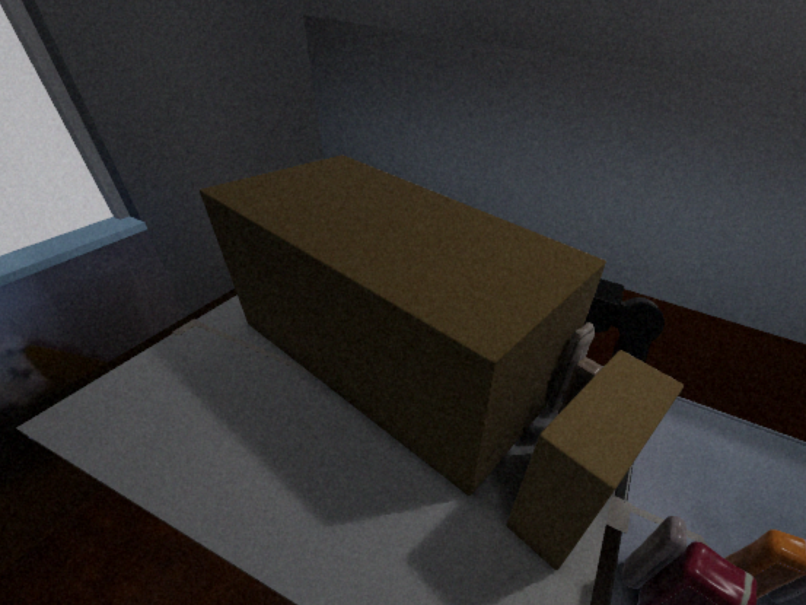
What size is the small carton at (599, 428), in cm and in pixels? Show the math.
Physical size ≈ 29.2 cm
Opposite edges: (522, 540), (645, 364)
Apparent size = √((645 − 522)² + (540 − 364)²) = 215 px
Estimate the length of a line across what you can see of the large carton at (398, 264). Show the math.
Physical size ≈ 40.7 cm
Opposite edges: (313, 374), (450, 198)
Apparent size = √((450 − 313)² + (374 − 198)²) = 223 px
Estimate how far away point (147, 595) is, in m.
1.575
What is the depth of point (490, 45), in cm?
167.4
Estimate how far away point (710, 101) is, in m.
1.476
